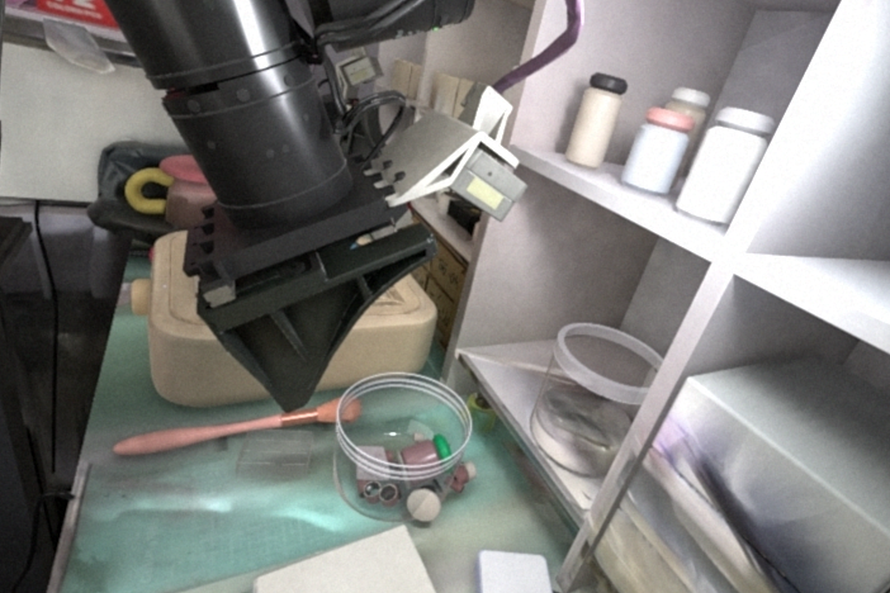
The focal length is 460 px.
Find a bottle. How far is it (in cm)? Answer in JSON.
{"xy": [664, 136], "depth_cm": 30.5}
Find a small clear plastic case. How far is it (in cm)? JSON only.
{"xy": [256, 446], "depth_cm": 37.2}
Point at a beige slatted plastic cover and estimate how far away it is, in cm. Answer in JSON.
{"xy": [190, 365], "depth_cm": 38.2}
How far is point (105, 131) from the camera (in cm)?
68.9
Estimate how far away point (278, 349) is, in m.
0.220
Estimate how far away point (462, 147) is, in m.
0.201
